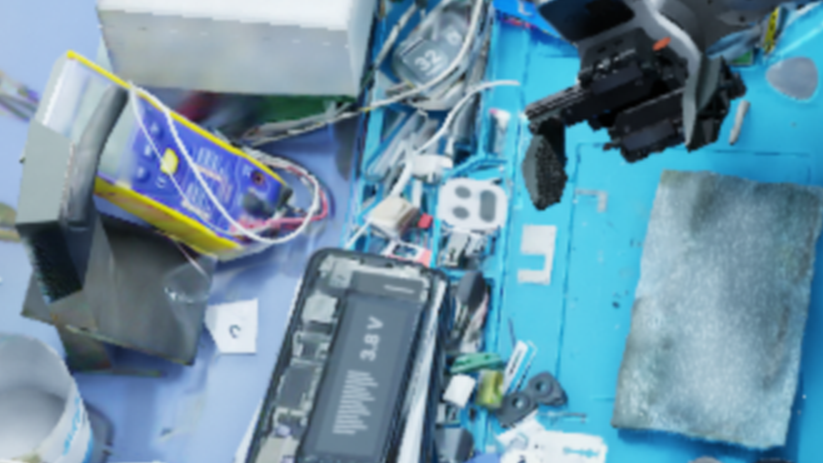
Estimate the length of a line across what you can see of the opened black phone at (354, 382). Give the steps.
Real span ≈ 7.6 cm
Edge pixels: (273, 362), (404, 395)
Apparent span = sqrt((404 - 273)^2 + (395 - 362)^2) = 135 px
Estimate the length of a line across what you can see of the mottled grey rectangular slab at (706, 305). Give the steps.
Real span ≈ 9.9 cm
Edge pixels: (635, 294), (805, 321)
Apparent span = sqrt((805 - 635)^2 + (321 - 294)^2) = 172 px
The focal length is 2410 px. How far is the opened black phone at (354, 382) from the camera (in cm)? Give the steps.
Distance from the camera = focal length * real span / apparent span = 2410 * 7.6 / 135 = 135.7 cm
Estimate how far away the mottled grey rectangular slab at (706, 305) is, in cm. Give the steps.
Distance from the camera = focal length * real span / apparent span = 2410 * 9.9 / 172 = 138.7 cm
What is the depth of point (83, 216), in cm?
125.3
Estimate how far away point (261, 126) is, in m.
1.44
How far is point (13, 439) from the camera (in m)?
1.34
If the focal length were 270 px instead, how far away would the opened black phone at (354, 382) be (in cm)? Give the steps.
Distance from the camera = focal length * real span / apparent span = 270 * 7.6 / 135 = 15.2 cm
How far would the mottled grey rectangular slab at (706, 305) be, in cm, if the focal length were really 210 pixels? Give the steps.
Distance from the camera = focal length * real span / apparent span = 210 * 9.9 / 172 = 12.1 cm
